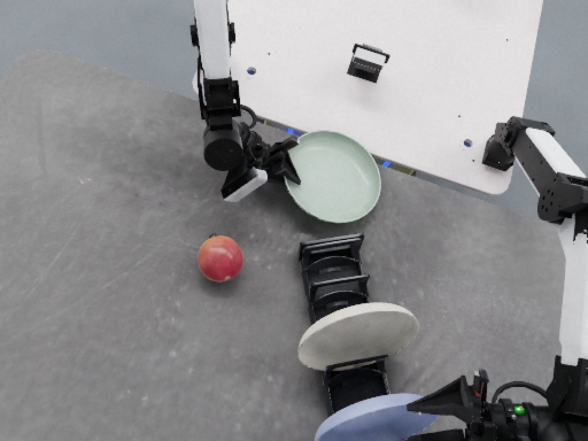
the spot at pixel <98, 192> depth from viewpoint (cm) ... 101.2
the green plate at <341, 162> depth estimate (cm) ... 107.1
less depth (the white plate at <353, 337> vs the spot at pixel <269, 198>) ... white plate at <353, 337>
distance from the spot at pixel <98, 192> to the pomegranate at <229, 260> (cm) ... 29.5
